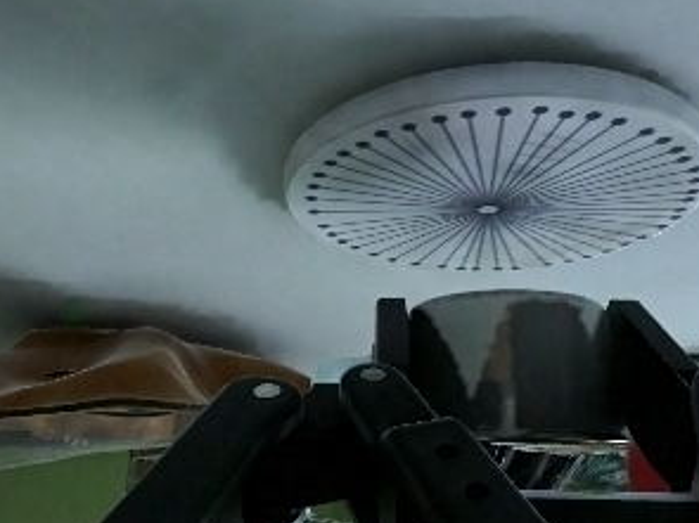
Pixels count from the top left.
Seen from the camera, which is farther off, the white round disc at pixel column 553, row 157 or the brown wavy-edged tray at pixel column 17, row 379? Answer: brown wavy-edged tray
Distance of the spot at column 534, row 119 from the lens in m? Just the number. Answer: 0.136
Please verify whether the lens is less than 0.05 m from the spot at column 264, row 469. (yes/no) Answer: no
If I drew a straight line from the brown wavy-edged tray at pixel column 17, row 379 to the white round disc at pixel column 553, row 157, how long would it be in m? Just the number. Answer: 0.246
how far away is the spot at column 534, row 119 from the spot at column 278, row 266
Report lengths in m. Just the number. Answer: 0.133
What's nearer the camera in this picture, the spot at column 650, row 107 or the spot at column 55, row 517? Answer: spot at column 650, row 107
